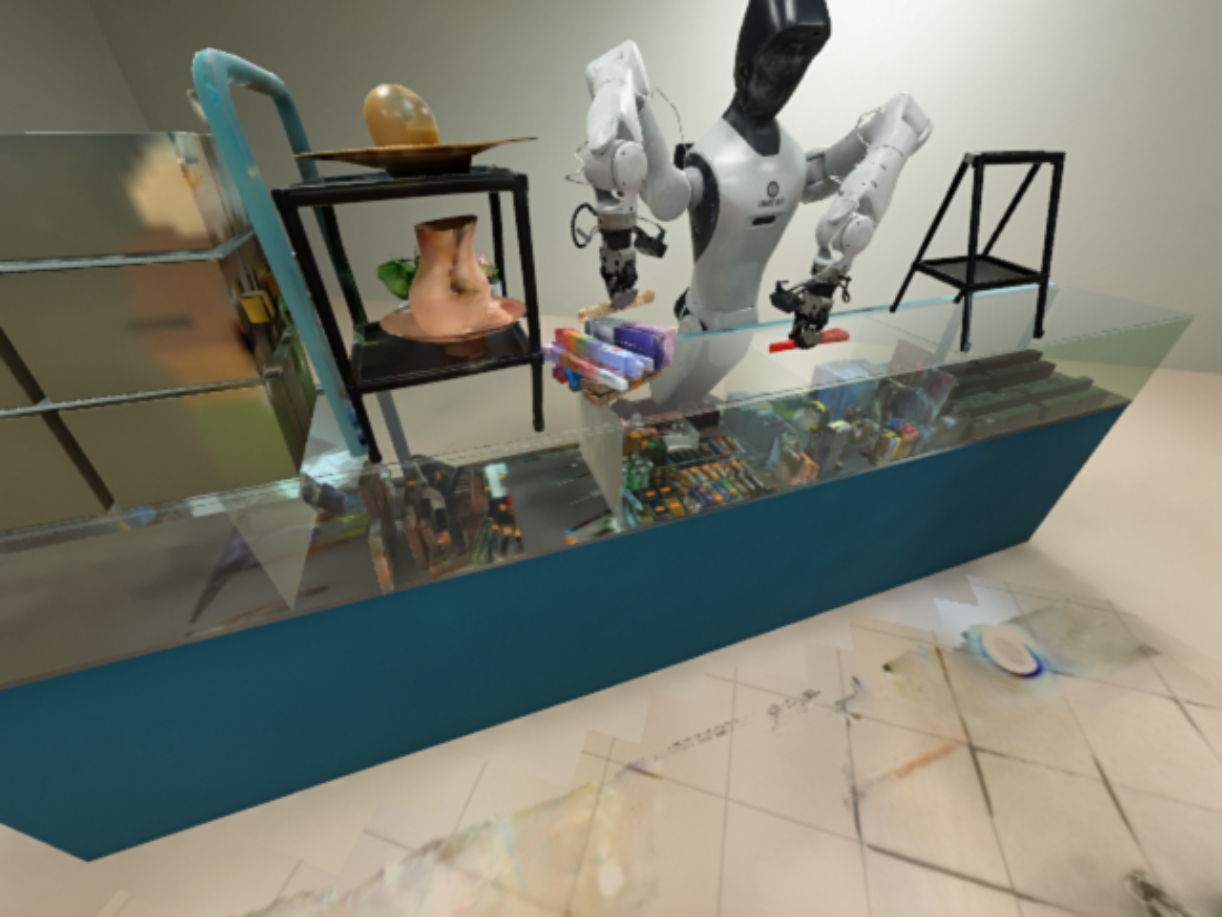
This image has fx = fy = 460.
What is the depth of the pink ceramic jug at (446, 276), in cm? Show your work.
Real size ≈ 11.0 cm
Edge pixels: (412, 280), (482, 272)
Size in pixels = sqrt((482 - 412)^2 + (280 - 272)^2) = 70 px
Distance from the camera = focal length * real size / size in pixels = 460 * 11.0 / 70 = 72.3 cm
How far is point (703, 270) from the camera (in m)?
1.372
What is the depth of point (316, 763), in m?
1.119
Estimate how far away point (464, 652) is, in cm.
106.8
